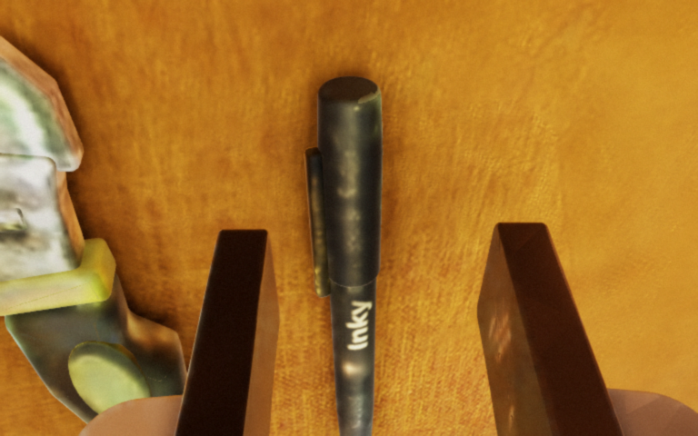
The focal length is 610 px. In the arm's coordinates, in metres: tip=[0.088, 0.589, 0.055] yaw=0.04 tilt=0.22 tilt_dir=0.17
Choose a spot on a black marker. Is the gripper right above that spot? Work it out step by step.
Black marker: pixel (350, 336)
Where the gripper would land: (330, 127)
Gap right in the image: about 0.004 m
Gap up in the image: about -0.064 m
Image right, in the arm's axes = (cos(yaw), sin(yaw)) = (cos(0.04), sin(0.04)) = (0.999, 0.040)
Image up, in the arm's axes = (-sin(yaw), cos(yaw)) = (-0.040, 0.999)
Move = gap right * image right + gap up * image up = 0.004 * (0.999, 0.040) + (-0.064) * (-0.040, 0.999) = (0.007, -0.064) m
New position = tip + move = (0.088, 0.589) + (0.007, -0.064) = (0.095, 0.525) m
Length of the move = sqrt(0.007^2 + (-0.064)^2) = 0.064 m
Lined up (within 0.02 m)? 0.064 >= 0.02, so no
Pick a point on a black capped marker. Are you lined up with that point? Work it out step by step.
Black capped marker: pixel (353, 242)
Where the gripper would land: (330, 127)
Gap right in the image: about 0.005 m
Gap up in the image: about -0.029 m
Image right, in the arm's axes = (cos(yaw), sin(yaw)) = (cos(0.04), sin(0.04)) = (0.999, 0.040)
Image up, in the arm's axes = (-sin(yaw), cos(yaw)) = (-0.040, 0.999)
Move = gap right * image right + gap up * image up = 0.005 * (0.999, 0.040) + (-0.029) * (-0.040, 0.999) = (0.006, -0.029) m
New position = tip + move = (0.088, 0.589) + (0.006, -0.029) = (0.094, 0.560) m
Length of the move = sqrt(0.006^2 + (-0.029)^2) = 0.030 m
Lined up (within 0.02 m)? 0.030 >= 0.02, so no
